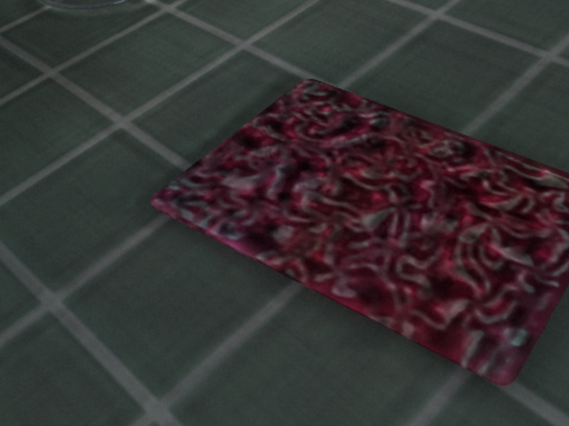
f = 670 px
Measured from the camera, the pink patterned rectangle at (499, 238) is 14.1 centimeters away.
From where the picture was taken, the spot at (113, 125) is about 18.8 centimeters away.
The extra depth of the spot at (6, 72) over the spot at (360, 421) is 9.4 centimeters.
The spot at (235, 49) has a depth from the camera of 20.8 centimeters.
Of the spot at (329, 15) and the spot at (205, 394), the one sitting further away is the spot at (329, 15).
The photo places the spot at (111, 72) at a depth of 20.7 centimeters.
